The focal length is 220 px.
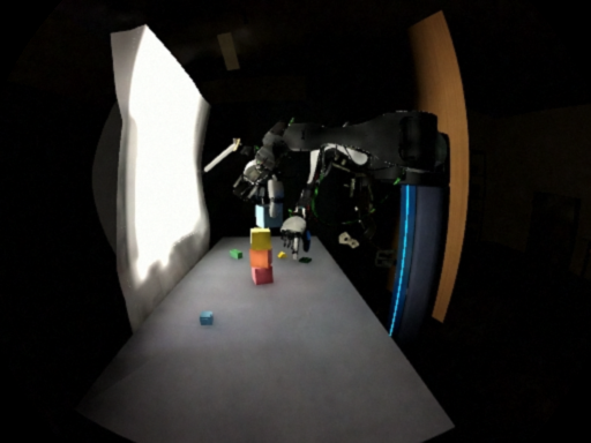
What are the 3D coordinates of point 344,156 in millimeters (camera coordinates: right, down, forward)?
(218, -290, 942)

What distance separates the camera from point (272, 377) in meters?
0.326

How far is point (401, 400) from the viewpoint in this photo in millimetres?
249

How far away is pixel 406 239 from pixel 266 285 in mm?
523

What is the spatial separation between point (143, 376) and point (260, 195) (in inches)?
20.92

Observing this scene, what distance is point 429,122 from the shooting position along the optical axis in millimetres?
272

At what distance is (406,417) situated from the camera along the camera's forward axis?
0.702ft

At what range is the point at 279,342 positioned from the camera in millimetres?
428

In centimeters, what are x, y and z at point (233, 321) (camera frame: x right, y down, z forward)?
(-15.3, 24.7, 49.6)

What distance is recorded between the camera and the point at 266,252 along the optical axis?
0.681 metres

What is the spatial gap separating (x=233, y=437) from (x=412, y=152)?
0.497 m

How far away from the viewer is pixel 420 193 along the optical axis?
65.5 centimetres

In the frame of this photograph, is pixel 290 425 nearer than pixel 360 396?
Yes

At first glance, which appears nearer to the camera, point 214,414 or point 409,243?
point 214,414

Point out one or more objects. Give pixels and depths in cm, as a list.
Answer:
- orange cube block [264,262]: 68.8 cm
- large yellow cube block [257,238]: 67.4 cm

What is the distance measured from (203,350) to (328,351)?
0.850 ft

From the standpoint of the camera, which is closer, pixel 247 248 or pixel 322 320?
pixel 322 320

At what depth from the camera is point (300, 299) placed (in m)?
0.614
